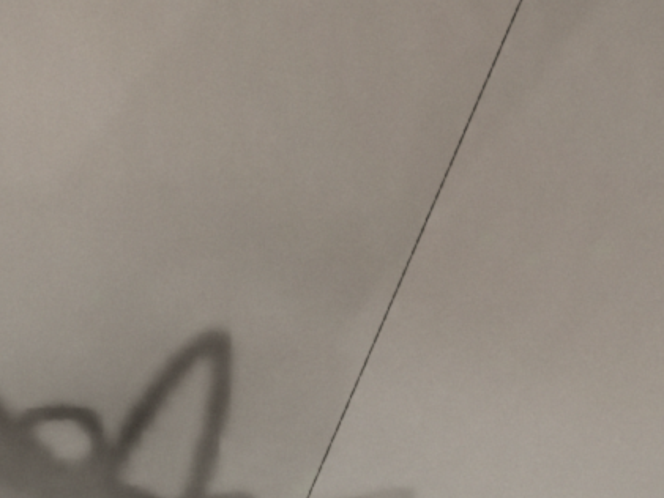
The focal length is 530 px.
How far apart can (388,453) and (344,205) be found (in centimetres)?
8.3

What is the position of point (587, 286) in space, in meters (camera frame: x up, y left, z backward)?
(-0.013, -0.076, -0.208)

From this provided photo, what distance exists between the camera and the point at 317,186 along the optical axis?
15.4 cm

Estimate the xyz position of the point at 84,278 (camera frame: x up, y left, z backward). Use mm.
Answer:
(-8, 65, -126)

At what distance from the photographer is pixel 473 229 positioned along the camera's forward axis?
18.2 cm

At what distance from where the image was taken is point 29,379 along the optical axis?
12.3 cm

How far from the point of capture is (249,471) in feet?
0.525

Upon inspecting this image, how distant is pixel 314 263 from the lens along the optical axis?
6.23 inches

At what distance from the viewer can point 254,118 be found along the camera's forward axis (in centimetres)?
14.2

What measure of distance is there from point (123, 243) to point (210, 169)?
0.030 m

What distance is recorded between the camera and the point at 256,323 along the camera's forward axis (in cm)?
15.2

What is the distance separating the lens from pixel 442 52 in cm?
16.6

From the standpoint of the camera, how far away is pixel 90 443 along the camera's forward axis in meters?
0.134

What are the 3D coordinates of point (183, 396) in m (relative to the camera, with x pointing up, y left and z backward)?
(-0.043, 0.044, -0.145)
